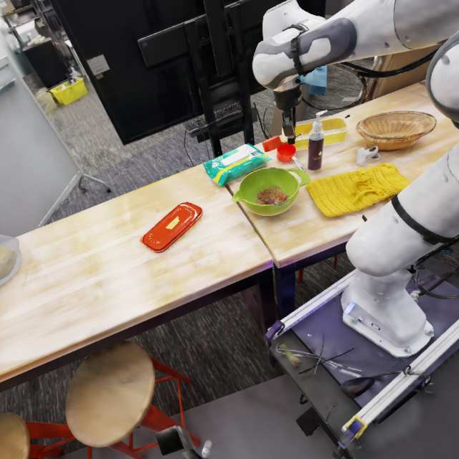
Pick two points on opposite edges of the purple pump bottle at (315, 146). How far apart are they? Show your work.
Real span: about 21.1 cm
Edge pixels: (313, 172), (319, 111)
Span in the image = sqrt((319 - 313)^2 + (172 - 111)^2) = 61 px
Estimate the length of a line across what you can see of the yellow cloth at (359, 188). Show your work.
Real span: about 28.2 cm
Edge pixels: (314, 201), (405, 176)
Span in the image = sqrt((405 - 314)^2 + (201 - 176)^2) = 94 px
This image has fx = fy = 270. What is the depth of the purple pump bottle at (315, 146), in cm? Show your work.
Depth = focal length * real span / span in the image = 270 * 21.1 / 61 = 93.4 cm
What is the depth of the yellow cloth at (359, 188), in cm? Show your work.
Depth = focal length * real span / span in the image = 270 * 28.2 / 94 = 81.0 cm
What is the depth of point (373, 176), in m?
0.869
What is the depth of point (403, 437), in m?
0.613
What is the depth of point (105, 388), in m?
0.964
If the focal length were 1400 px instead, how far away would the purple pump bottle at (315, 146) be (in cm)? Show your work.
Depth = focal length * real span / span in the image = 1400 * 21.1 / 61 = 484.3 cm
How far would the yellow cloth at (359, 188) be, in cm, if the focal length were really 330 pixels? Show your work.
Depth = focal length * real span / span in the image = 330 * 28.2 / 94 = 99.0 cm
